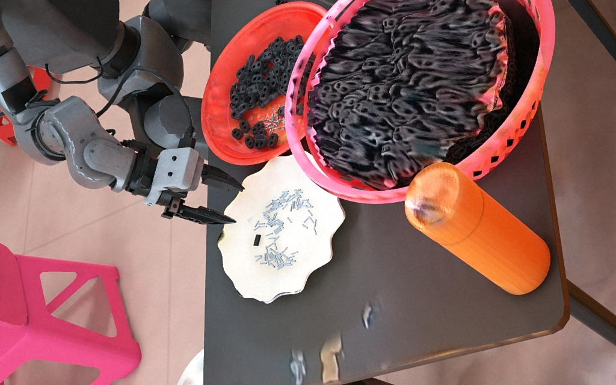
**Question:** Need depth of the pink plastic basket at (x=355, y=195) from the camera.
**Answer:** 1.015 metres

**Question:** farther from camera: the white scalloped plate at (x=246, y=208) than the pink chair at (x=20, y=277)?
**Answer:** no

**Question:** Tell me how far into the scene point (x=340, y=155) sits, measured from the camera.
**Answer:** 1.077 metres

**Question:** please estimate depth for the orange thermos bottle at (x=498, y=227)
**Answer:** 0.884 metres

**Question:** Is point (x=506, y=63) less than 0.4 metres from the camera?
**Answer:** no

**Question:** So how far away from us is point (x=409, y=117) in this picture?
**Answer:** 1.044 metres

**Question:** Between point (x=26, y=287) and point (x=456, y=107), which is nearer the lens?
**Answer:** point (x=456, y=107)

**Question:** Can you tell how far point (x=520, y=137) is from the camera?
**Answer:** 1.012 metres

